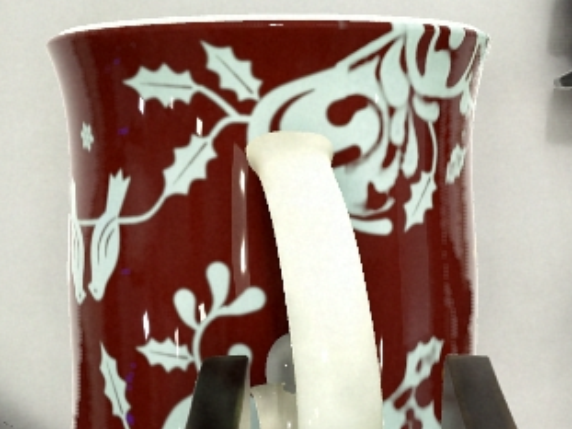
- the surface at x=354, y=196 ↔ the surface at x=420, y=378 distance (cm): 3.7
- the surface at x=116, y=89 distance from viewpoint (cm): 19.6
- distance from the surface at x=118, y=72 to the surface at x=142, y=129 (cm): 1.1
